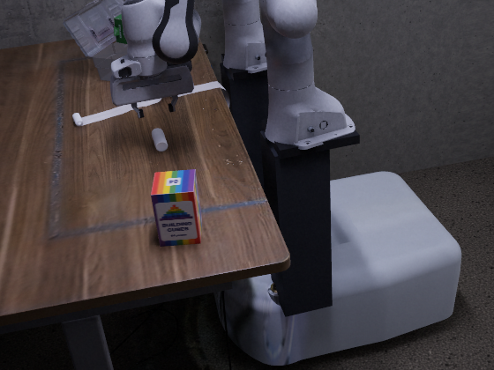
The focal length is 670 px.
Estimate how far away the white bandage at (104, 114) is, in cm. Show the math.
Real span ~ 15.2 cm
Opposite edges: (74, 120), (127, 111)
Span in the image = sqrt((127 - 74)**2 + (120 - 111)**2) = 54 px
Distance from the camera = focal length * real span / span in the image = 670 * 15.2 / 54 = 188.6 cm
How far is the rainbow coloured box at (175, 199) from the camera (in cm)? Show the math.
Real span ~ 14.9 cm
Opposite edges: (172, 170), (181, 244)
Span in the image = sqrt((181 - 172)**2 + (244 - 170)**2) = 75 px
Distance from the camera = focal length * real span / span in the image = 670 * 14.9 / 75 = 133.1 cm
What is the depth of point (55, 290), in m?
1.255
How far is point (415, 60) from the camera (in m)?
2.811
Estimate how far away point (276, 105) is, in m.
1.598
